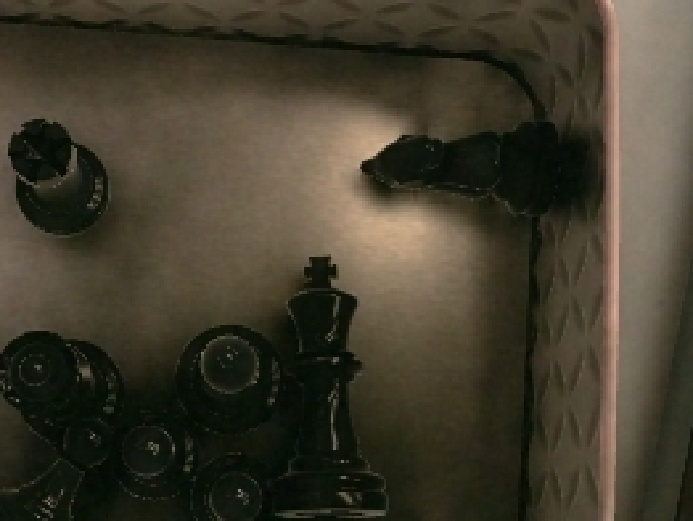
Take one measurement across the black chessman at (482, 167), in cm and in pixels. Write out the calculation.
Physical size: about 3.5 cm
Edge pixels: (359, 167), (560, 167)
Size in pixels = 560 - 359 = 201 px
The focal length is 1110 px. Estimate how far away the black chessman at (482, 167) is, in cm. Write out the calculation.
Distance = focal length * physical size / size in pixels = 1110 * 3.5 / 201 = 19.3 cm
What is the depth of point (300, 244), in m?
0.209
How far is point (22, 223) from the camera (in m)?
0.212
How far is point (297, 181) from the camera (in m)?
0.211
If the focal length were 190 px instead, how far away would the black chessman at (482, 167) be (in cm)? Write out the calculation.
Distance = focal length * physical size / size in pixels = 190 * 3.5 / 201 = 3.3 cm
